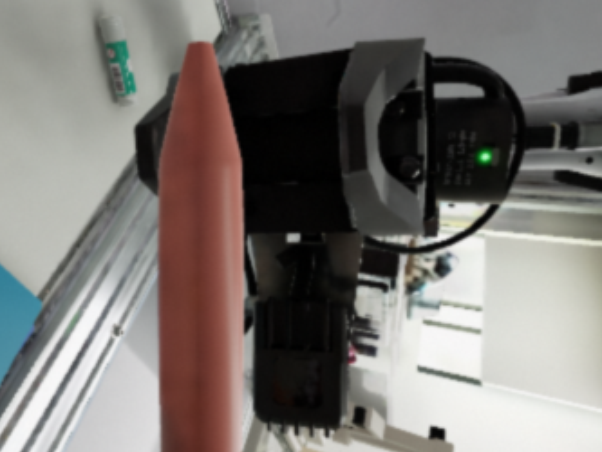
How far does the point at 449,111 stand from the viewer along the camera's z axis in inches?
9.83

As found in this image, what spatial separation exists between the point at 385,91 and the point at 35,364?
33.7cm

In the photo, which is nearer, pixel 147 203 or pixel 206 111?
pixel 206 111

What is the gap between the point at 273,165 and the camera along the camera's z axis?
182 millimetres

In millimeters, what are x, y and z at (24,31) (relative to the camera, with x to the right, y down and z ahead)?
(-210, -146, 288)

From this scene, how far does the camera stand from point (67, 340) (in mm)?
350

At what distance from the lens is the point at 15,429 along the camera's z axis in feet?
1.001

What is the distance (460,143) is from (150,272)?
342mm

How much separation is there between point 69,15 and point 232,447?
1.264 ft

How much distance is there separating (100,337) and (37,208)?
143 mm

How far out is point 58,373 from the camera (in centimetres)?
34.4

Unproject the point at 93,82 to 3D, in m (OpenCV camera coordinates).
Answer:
(-0.192, -0.130, 0.363)

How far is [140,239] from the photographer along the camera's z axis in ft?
1.436

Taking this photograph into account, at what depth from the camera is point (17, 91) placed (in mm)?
287

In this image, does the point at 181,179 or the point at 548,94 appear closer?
the point at 181,179

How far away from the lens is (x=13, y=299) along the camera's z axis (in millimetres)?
288

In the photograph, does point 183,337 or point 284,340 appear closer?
point 183,337
